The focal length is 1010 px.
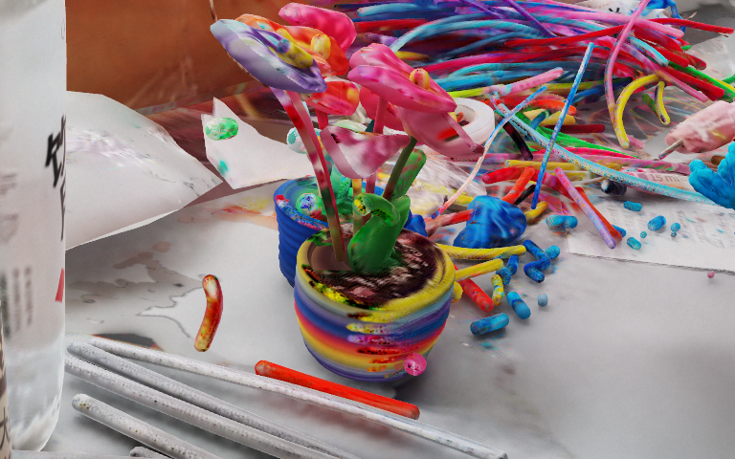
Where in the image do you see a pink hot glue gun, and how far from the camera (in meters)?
(716,135), 0.710 meters

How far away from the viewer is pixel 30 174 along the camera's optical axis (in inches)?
12.95

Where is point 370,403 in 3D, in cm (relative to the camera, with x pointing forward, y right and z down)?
(41.8, 0.1, 7.2)

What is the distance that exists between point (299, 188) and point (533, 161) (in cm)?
20.6

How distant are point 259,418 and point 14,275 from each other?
118mm

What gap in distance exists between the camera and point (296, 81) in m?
0.374

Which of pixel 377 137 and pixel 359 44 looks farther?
pixel 359 44

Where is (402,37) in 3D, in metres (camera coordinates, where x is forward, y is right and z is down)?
(0.736, 0.025, -0.140)

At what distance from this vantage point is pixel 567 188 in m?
0.641

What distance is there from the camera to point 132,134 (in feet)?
1.890

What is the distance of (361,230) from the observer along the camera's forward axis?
1.422 feet

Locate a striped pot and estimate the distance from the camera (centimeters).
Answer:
(355, 291), 43.5 centimeters

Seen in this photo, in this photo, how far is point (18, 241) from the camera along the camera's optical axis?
333 mm

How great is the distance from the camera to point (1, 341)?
297mm

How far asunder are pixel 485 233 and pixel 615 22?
1.040ft

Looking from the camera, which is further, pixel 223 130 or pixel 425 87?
pixel 223 130

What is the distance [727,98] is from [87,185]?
0.579 m

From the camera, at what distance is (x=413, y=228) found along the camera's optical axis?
55.3 cm

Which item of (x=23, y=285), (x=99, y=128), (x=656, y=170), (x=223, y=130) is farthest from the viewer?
(x=656, y=170)
